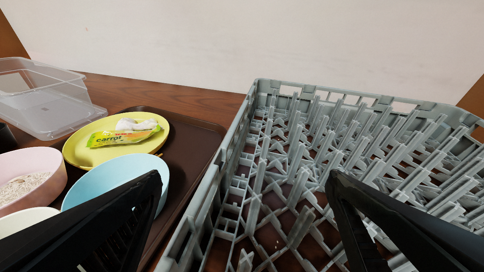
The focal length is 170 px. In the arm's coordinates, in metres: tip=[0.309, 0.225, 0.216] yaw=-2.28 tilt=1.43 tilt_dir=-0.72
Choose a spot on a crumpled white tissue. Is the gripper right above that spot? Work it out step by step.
Crumpled white tissue: pixel (127, 124)
Spot straight below the gripper: (230, 268)
Error right in the picture ~ -0.249 m
Error up in the picture ~ 0.245 m
Picture right, in the arm's axes = (cos(yaw), sin(yaw)) = (cos(-2.28), sin(-2.28)) = (-0.651, -0.759)
Picture up, in the arm's axes = (-sin(yaw), cos(yaw)) = (0.759, -0.651)
Move = error right * picture right + error up * picture up = -0.249 * (-0.651, -0.759) + 0.245 * (0.759, -0.651) = (0.348, 0.029) m
New position = tip + move = (0.309, 0.225) + (0.348, 0.029) = (0.657, 0.254) m
Distance to move = sqrt(0.348**2 + 0.029**2) = 0.349 m
Lined up (within 0.02 m)? 0.349 >= 0.02, so no
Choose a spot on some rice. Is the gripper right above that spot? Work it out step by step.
Rice: pixel (2, 198)
Spot straight below the gripper: (230, 268)
Error right in the picture ~ -0.323 m
Error up in the picture ~ 0.066 m
Picture right, in the arm's axes = (cos(yaw), sin(yaw)) = (cos(-2.28), sin(-2.28)) = (-0.651, -0.759)
Picture up, in the arm's axes = (-sin(yaw), cos(yaw)) = (0.759, -0.651)
Move = error right * picture right + error up * picture up = -0.323 * (-0.651, -0.759) + 0.066 * (0.759, -0.651) = (0.260, 0.202) m
New position = tip + move = (0.309, 0.225) + (0.260, 0.202) = (0.569, 0.427) m
Distance to move = sqrt(0.260**2 + 0.202**2) = 0.329 m
Lined up (within 0.02 m)? 0.329 >= 0.02, so no
